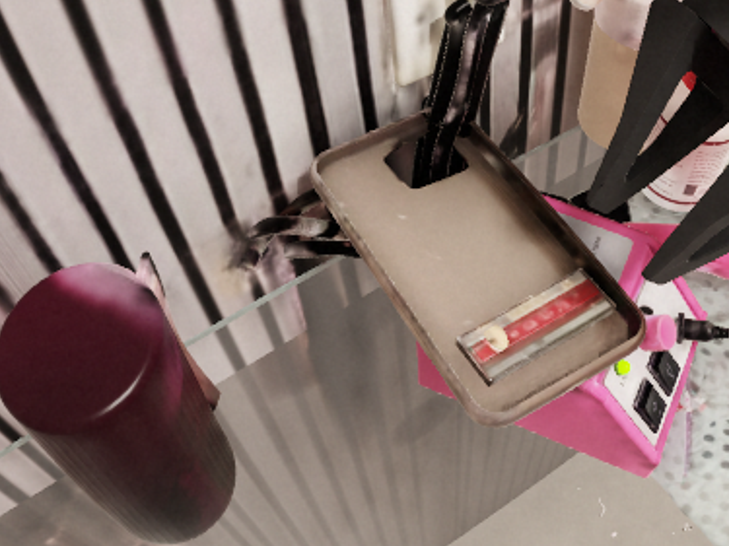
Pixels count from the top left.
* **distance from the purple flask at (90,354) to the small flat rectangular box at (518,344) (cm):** 15
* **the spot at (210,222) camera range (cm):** 34
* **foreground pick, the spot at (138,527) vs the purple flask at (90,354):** purple flask at (90,354)
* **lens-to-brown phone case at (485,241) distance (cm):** 31
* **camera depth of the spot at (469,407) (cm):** 26
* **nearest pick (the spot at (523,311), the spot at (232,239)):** spot at (523,311)
